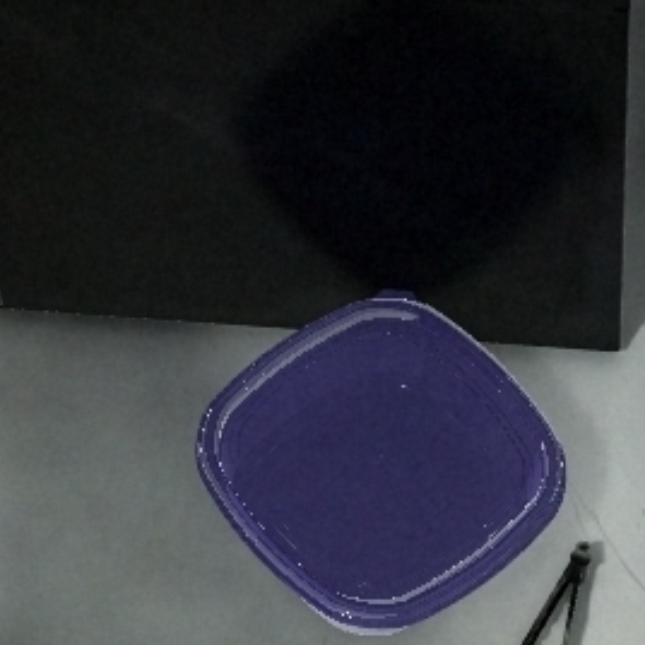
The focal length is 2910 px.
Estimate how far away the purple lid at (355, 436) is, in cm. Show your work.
Actual size ≈ 17.9 cm
Edges: (279, 344), (481, 586)
Size in the image = sqrt((481 - 279)^2 + (586 - 344)^2) = 315 px
Distance = focal length * actual size / size in the image = 2910 * 17.9 / 315 = 165.4 cm
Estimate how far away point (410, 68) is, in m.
1.441
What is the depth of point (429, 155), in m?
1.507
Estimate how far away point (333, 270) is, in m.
1.613
